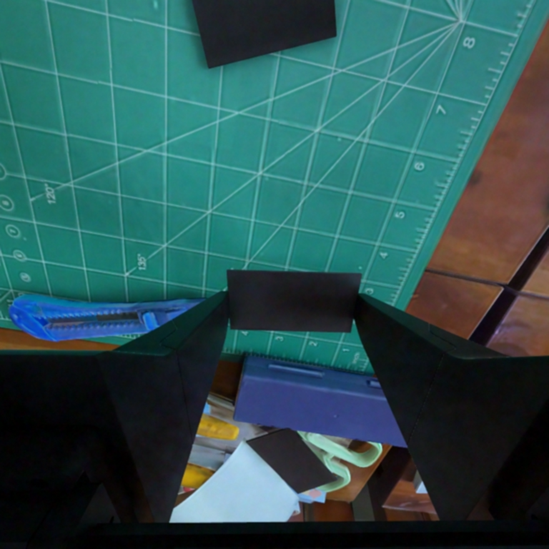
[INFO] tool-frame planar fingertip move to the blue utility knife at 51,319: Left 15.9 cm, then down 3.7 cm.
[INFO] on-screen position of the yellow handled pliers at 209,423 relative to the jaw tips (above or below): Below.
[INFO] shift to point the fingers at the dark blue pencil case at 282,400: Left 0.1 cm, then down 9.5 cm.
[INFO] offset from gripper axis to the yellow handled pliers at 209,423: Left 6.0 cm, then down 13.4 cm.
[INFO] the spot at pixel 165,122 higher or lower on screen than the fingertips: Higher.
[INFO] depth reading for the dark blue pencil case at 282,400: 17.2 cm.
